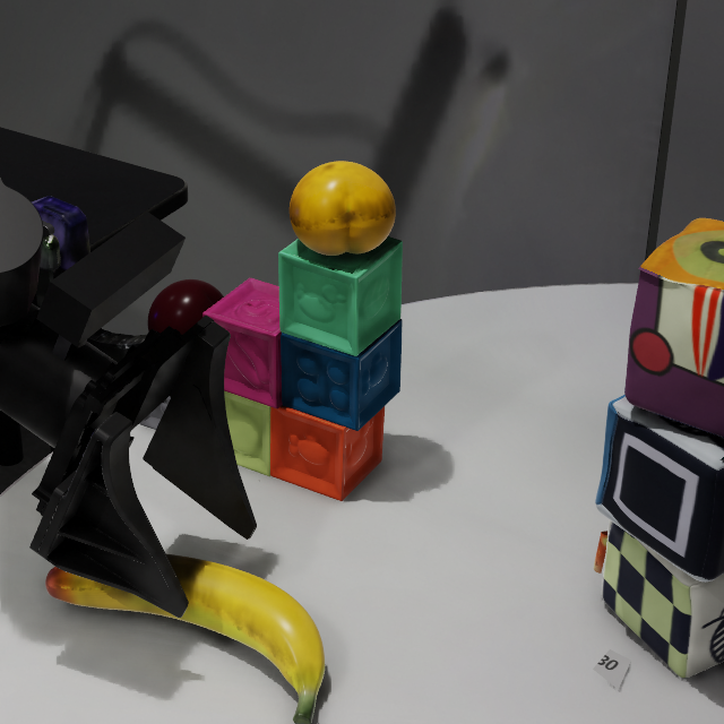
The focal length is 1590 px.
1. The orange red block located at 317,457 is how far from the yellow fruit located at 356,215 in centimeters? Just the number.
16.9
2. Find the distance between the surface at 161,669 and the blue block located at 313,390. In centimeters, please. Just the number.
20.1
3. Tell me the distance between the camera and the orange red block located at 317,457. In centimeters, please. Just the number.
99.3
4. Of the two, the surface at 716,459 and the yellow fruit located at 356,215, which one is farther back?
yellow fruit located at 356,215
5. Report the depth value at the blue block located at 313,390. In centimeters, please. Just the number.
97.4
6. how far away is the surface at 508,500 from the camera in this shot
In centimeters, please. Just the number.
100.2
7. Of the surface at 484,364 and the surface at 586,234, which sits deeper in the scene?
surface at 586,234
